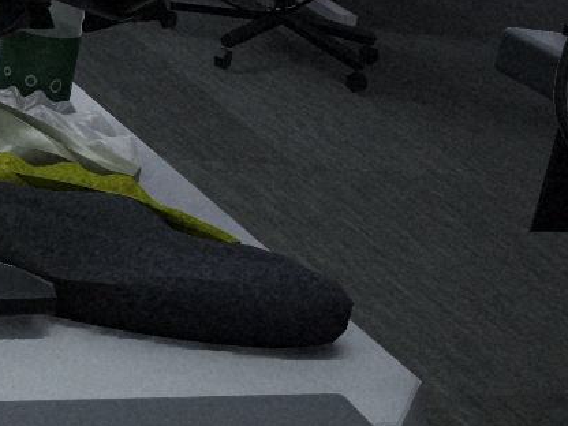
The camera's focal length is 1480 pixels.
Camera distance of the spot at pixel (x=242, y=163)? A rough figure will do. about 3.1 m
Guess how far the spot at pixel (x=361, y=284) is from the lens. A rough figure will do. about 2.6 m
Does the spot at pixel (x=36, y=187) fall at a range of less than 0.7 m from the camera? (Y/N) N
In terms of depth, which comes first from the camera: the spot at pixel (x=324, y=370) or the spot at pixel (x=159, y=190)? the spot at pixel (x=324, y=370)
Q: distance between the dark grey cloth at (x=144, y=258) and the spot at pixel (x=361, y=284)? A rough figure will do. about 1.7 m
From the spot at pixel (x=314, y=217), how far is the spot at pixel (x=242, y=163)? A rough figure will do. about 0.3 m
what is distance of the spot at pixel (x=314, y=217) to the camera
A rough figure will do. about 2.9 m
